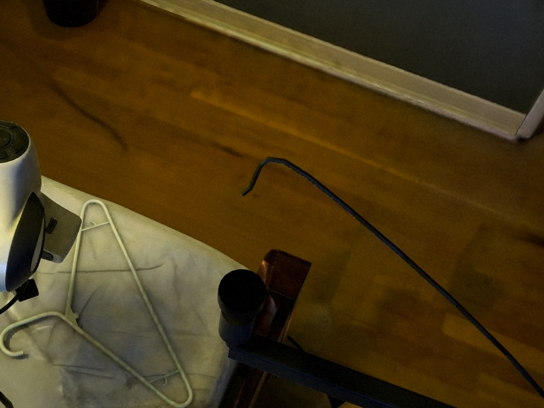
Which object lies further away from the lens, the spot at (187, 343) or the spot at (147, 81)? -> The spot at (147, 81)
Not the pixel distance, the real one: how far is the spot at (147, 81) from the white hanger at (68, 313)? -> 1.24 m
I need to know which is nearer the camera, the spot at (303, 407) or the white hanger at (68, 313). -> The white hanger at (68, 313)
I need the actual distance from the spot at (525, 222) to the spot at (187, 343), not the on-screen one. -> 1.32 m
dist the spot at (25, 373) to the spot at (293, 127)? -> 1.31 m
what is distance between the spot at (232, 66) and the spot at (303, 407) -> 1.12 m
Between the spot at (525, 222) and the spot at (25, 373), which is nearer the lens? -> The spot at (25, 373)
